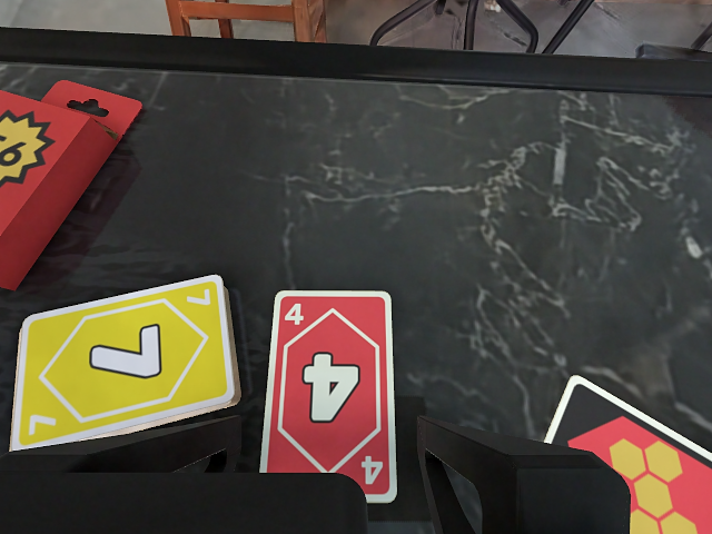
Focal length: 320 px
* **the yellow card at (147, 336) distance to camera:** 13.7 centimeters.
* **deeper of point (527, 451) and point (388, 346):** Point (388, 346).
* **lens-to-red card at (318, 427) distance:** 13.5 centimeters.
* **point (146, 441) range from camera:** 7.4 centimeters.
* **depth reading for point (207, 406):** 12.8 centimeters.
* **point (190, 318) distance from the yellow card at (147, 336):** 1.9 centimeters.
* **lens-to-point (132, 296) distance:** 14.3 centimeters.
